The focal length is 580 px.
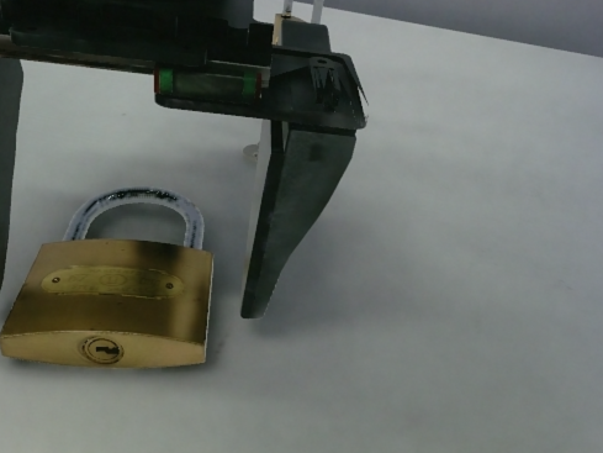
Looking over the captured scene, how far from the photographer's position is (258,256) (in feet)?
0.634

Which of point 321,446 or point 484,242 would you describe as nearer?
point 321,446

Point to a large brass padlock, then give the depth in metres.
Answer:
(77, 300), 0.200 metres

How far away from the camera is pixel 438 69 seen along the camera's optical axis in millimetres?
506

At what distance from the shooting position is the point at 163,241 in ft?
0.857

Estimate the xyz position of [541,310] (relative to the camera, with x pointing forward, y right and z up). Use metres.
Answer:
(0.261, 0.108, -0.038)

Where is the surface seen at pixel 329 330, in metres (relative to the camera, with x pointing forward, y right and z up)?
(0.232, 0.011, -0.041)

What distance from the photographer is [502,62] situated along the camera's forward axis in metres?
0.550

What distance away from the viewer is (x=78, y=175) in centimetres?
29.3

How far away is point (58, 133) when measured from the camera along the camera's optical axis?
0.324 m

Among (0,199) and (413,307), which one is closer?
(0,199)

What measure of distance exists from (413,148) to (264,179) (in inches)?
8.46

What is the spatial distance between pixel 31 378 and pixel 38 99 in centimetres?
21.7

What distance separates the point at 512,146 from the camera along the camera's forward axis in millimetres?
400

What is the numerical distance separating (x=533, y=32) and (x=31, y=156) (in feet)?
1.853

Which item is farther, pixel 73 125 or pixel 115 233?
pixel 73 125

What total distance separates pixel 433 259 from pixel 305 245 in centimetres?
6.2

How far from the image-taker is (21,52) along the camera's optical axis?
0.518 feet
